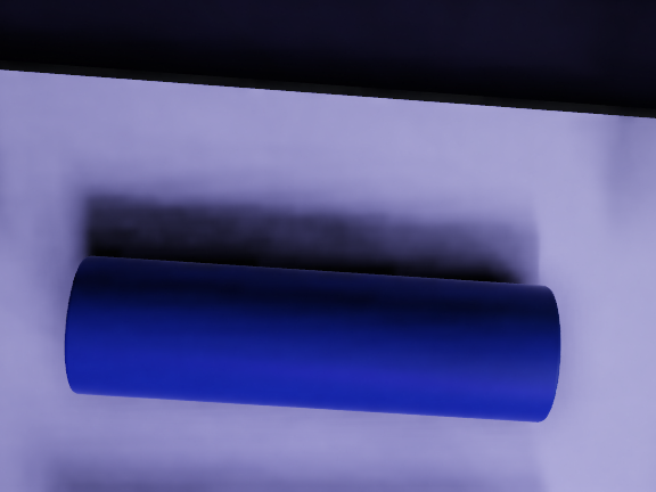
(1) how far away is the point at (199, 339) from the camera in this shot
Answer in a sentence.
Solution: The camera sees the point at (199, 339) at a depth of 9.5 cm.
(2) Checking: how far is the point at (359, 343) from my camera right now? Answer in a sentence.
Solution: The point at (359, 343) appears at a camera distance of 9.5 cm.
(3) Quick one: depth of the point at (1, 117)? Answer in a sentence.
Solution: The estimated depth of the point at (1, 117) from the camera is 10.2 cm.
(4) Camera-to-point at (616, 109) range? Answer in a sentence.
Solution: Looking through the camera, the point at (616, 109) is about 10.5 cm away.
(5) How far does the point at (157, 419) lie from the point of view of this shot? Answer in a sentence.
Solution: The distance from the camera to the point at (157, 419) comes out to 11.4 cm.
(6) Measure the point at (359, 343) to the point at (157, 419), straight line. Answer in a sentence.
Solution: The distance from the point at (359, 343) to the point at (157, 419) is 3.2 cm.
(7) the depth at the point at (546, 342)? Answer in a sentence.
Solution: The photo places the point at (546, 342) at a depth of 9.6 cm.
